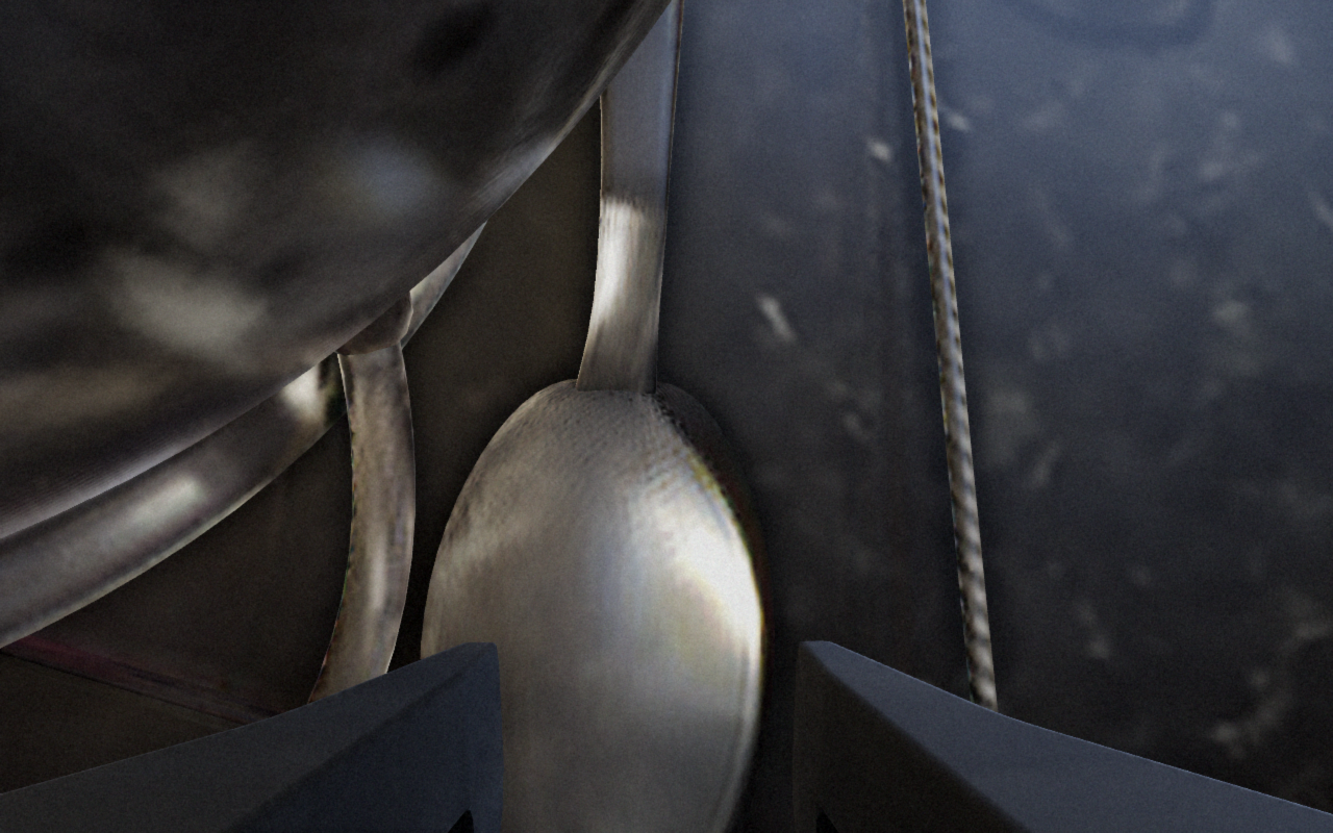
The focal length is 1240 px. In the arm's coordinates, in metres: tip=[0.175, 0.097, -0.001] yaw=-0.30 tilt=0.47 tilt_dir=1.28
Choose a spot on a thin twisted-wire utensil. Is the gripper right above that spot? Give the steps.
Thin twisted-wire utensil: pixel (953, 375)
Spot straight below the gripper: (652, 696)
Offset right in the picture ≈ 0.033 m
Offset up in the picture ≈ 0.034 m
Picture right, in the arm's axes = (cos(yaw), sin(yaw)) = (cos(-0.30), sin(-0.30)) = (0.955, -0.296)
Picture up, in the arm's axes = (-sin(yaw), cos(yaw)) = (0.296, 0.955)
Move = offset right × picture right + offset up × picture up = 0.033 × (0.955, -0.296) + 0.034 × (0.296, 0.955) = (0.042, 0.023) m
Target = tip + move = (0.175, 0.097) + (0.042, 0.023) = (0.217, 0.120) m
Length of the move = √(0.042² + 0.023²) = 0.048 m
Lined up (within 0.02 m)? 0.048 ≥ 0.02, so no
